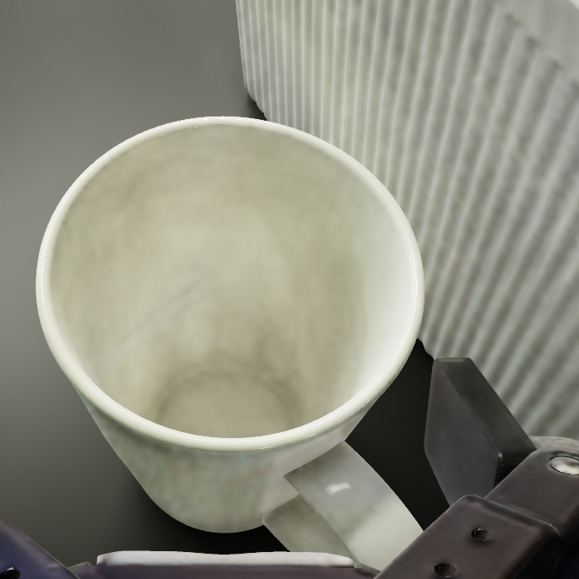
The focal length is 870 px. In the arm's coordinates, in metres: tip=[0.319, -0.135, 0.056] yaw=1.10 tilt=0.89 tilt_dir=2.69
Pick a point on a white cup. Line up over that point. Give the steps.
White cup: pixel (230, 267)
Spot straight below the gripper: (209, 498)
Gap right in the picture ≈ 0.007 m
Gap up in the picture ≈ 0.052 m
Picture right, in the arm's axes = (cos(yaw), sin(yaw)) = (cos(1.10), sin(1.10)) = (0.454, 0.891)
Picture up, in the arm's axes = (-sin(yaw), cos(yaw)) = (-0.891, 0.454)
Move = gap right × picture right + gap up × picture up = 0.007 × (0.454, 0.891) + 0.052 × (-0.891, 0.454) = (-0.043, 0.030) m
Goal = tip + move = (0.319, -0.135) + (-0.043, 0.030) = (0.276, -0.105) m
Length of the move = √((-0.043)² + 0.030²) = 0.052 m
Already lined up (within 0.02 m)? 0.052 ≥ 0.02, so no
